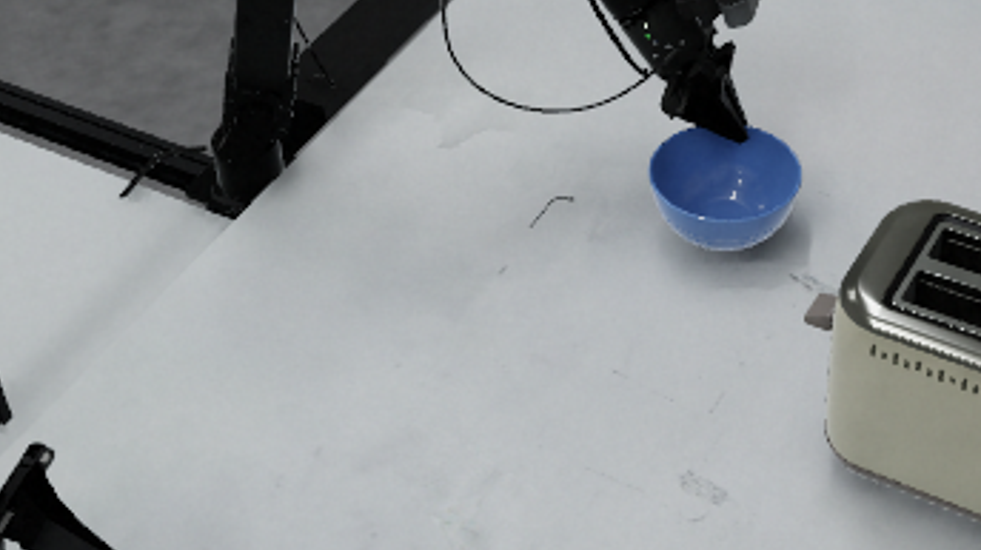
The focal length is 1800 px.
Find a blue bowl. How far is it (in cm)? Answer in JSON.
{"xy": [697, 175], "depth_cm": 158.8}
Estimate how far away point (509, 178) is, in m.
1.630
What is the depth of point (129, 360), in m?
1.478
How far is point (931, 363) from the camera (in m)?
1.217
